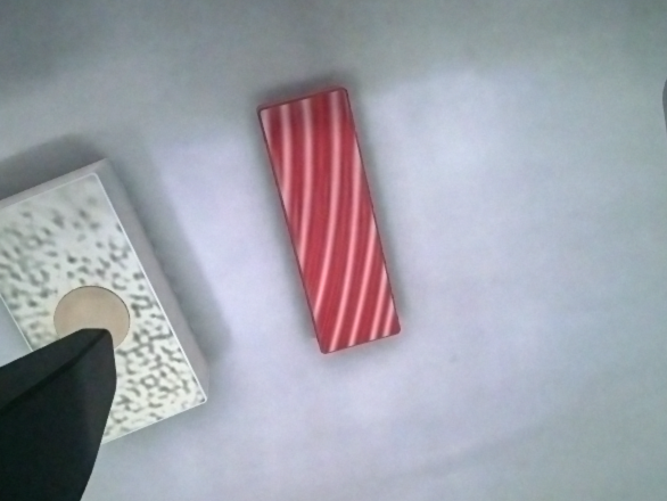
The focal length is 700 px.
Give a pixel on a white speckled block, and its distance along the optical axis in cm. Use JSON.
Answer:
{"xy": [59, 272], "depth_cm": 17.8}

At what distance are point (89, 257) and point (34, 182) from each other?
0.033 m

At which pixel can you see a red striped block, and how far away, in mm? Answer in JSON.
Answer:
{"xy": [313, 121], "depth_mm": 189}

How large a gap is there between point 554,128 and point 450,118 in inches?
1.29

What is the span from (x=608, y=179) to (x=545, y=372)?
6.6 centimetres

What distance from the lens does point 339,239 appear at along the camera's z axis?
0.200 m

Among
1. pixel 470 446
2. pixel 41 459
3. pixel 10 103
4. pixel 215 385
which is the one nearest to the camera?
pixel 41 459

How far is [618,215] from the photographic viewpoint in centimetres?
22.2

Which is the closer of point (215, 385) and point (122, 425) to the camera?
point (122, 425)

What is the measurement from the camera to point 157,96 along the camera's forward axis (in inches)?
7.53

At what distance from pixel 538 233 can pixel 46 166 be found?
0.148 m

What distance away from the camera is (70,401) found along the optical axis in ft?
0.292

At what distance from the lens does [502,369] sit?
0.760 ft

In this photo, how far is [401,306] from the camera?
0.722 ft

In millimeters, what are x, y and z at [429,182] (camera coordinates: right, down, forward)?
(29, -20, 210)

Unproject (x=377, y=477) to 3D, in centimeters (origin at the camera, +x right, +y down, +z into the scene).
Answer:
(1.5, 7.7, 23.7)

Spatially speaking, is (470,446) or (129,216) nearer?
(129,216)

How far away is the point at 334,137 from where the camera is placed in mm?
191

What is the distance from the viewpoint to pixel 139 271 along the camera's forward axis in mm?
181
